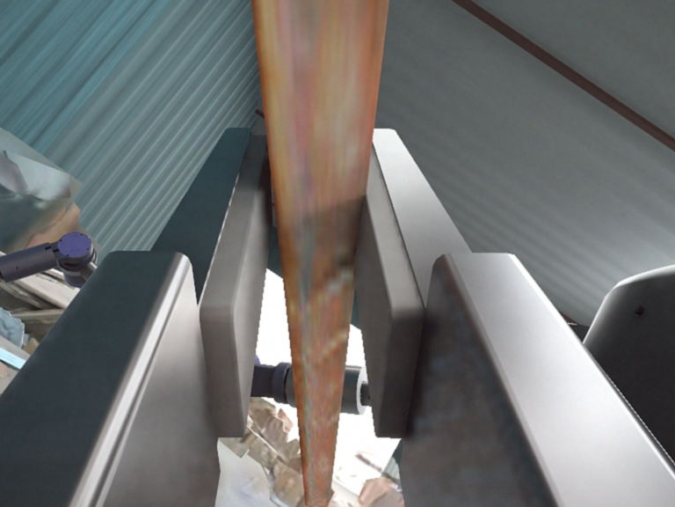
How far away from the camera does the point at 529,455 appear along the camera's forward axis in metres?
0.025

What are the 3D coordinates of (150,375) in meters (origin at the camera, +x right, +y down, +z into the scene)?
(-0.011, 0.007, 0.030)

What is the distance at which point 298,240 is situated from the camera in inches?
2.87

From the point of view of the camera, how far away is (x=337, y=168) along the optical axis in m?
0.061

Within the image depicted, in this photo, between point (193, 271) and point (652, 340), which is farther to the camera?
point (652, 340)

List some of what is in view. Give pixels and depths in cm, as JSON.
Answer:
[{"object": "reddish wooden panel", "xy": [303, 58], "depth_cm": 4.8}, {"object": "white template strip", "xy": [18, 363], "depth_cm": 119.7}]

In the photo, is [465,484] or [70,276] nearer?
[465,484]

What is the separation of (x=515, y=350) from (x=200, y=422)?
0.028 metres

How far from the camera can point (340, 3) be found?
4.4 centimetres

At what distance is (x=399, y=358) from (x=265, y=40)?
3.2cm

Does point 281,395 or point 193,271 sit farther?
point 281,395

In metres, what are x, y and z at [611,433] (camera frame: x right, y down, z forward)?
(0.014, 0.009, 0.027)

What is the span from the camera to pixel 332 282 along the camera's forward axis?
0.271 feet

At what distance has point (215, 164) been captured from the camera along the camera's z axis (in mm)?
70

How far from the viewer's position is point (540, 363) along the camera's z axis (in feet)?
0.101

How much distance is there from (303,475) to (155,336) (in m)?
0.187

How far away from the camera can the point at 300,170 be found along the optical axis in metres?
0.061

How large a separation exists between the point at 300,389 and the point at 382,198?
7.4 centimetres
